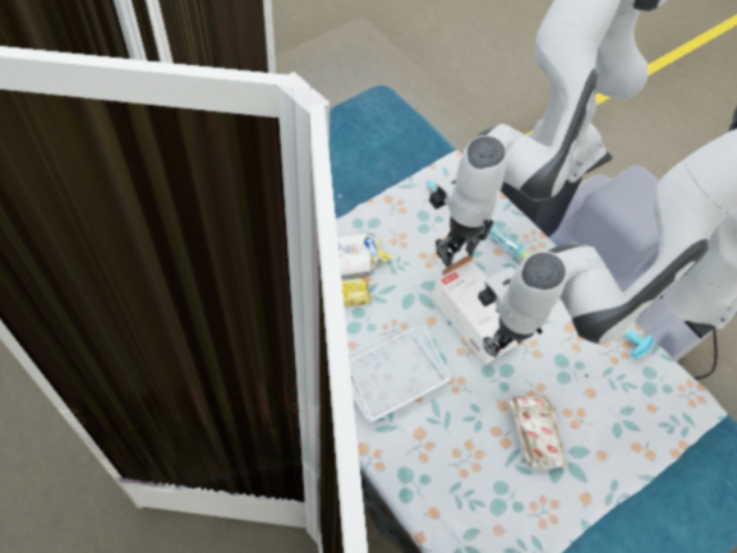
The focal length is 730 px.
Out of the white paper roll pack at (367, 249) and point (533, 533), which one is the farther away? white paper roll pack at (367, 249)
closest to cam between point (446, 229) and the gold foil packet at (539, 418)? gold foil packet at (539, 418)
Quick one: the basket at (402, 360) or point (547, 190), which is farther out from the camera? basket at (402, 360)
